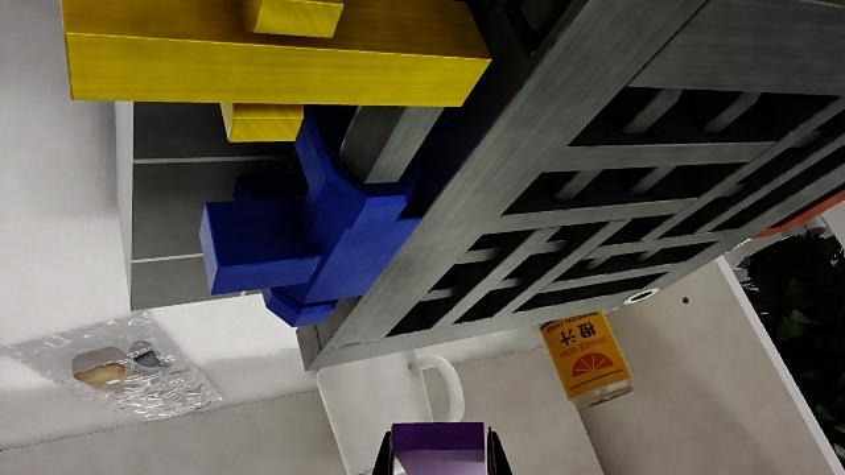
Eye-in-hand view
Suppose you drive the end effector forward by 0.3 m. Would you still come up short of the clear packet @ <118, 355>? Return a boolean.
false
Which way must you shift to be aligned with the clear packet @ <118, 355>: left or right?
left
